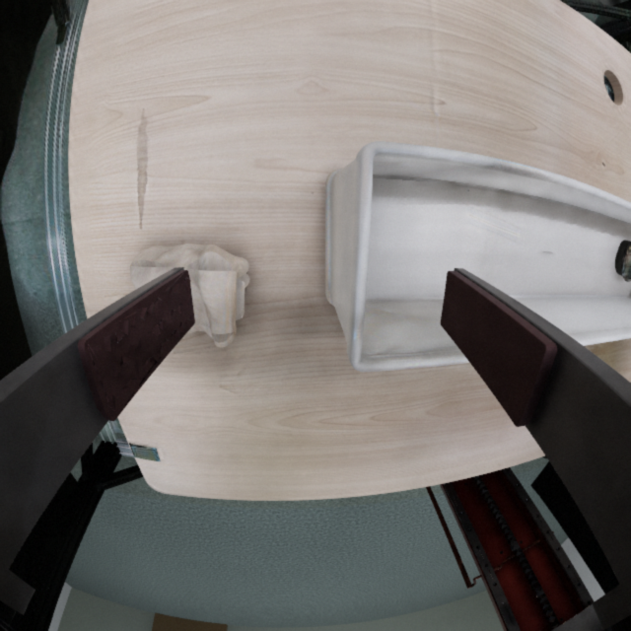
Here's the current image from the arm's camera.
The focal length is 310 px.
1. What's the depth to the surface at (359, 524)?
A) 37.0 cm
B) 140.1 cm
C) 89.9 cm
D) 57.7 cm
B)
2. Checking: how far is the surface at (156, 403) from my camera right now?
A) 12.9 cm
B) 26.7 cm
B)
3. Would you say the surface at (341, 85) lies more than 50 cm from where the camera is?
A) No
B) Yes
A)
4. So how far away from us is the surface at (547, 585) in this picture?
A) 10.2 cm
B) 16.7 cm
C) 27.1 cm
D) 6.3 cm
C)
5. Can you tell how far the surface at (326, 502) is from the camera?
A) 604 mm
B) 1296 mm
B)
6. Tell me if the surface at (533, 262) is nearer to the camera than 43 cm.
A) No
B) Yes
B)
